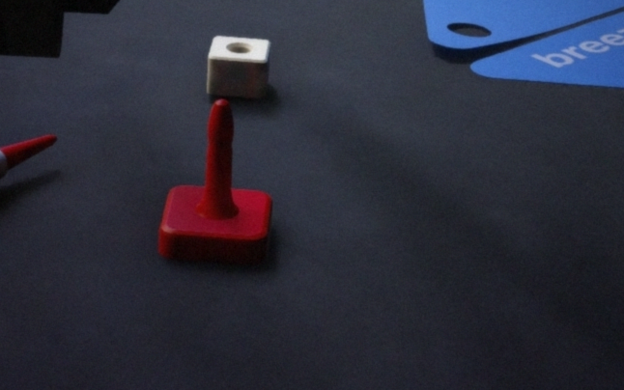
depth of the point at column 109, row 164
About 0.434 meters
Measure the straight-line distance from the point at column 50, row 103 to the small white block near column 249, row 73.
About 0.056 meters
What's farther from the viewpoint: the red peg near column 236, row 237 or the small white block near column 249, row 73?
The small white block
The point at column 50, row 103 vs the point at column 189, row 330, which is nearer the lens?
The point at column 189, row 330
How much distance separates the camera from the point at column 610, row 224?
About 0.423 meters
